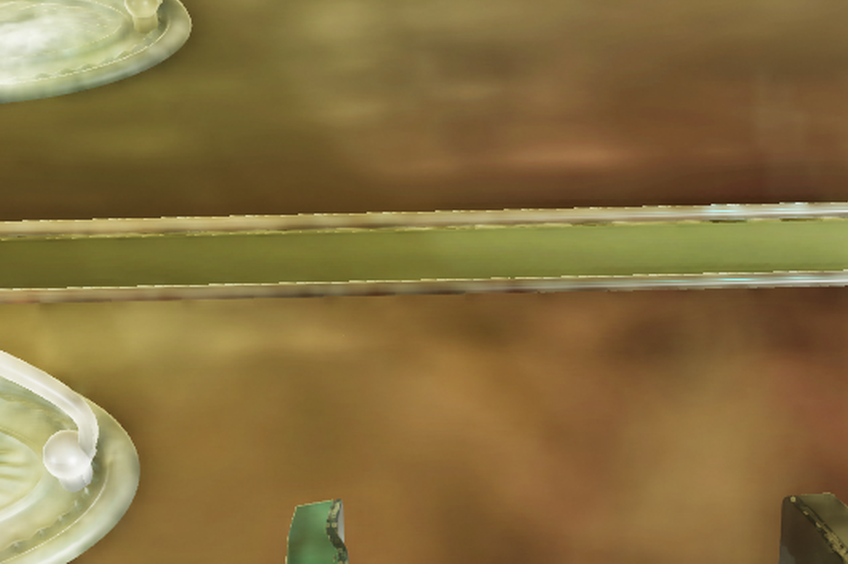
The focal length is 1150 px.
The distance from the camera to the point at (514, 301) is 22.7 cm.
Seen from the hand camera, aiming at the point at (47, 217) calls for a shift up.
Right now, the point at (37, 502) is 9.0 cm from the gripper tips.
